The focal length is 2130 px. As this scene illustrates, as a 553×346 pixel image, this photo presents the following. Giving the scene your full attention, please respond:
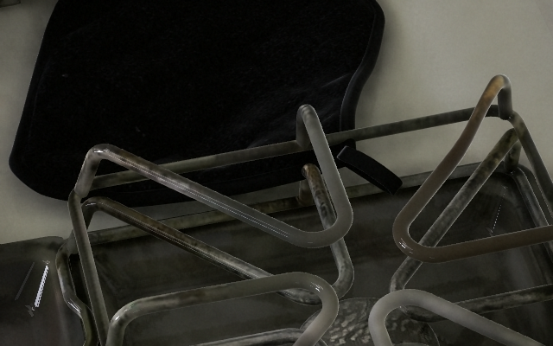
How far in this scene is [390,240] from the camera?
3.314ft

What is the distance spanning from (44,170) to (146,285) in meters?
0.073

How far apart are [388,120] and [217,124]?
84mm

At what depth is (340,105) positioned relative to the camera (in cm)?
100.8

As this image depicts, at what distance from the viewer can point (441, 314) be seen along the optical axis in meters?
0.863

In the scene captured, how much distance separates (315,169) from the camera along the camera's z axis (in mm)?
966

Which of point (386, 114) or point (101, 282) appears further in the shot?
point (386, 114)

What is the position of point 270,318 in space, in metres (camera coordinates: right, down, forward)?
(-0.003, 0.067, 0.978)

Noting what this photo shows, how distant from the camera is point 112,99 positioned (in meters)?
1.042

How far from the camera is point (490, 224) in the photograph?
1.013 meters

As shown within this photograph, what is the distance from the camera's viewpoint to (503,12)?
1101 millimetres

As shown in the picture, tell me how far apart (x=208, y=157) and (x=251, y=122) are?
0.221 ft

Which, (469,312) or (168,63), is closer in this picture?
(469,312)

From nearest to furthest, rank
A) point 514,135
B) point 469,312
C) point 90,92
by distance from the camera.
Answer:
point 469,312
point 514,135
point 90,92

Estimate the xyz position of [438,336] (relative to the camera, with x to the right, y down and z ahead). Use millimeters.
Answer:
(74, 74, 968)

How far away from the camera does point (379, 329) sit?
853mm

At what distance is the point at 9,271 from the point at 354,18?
0.745ft
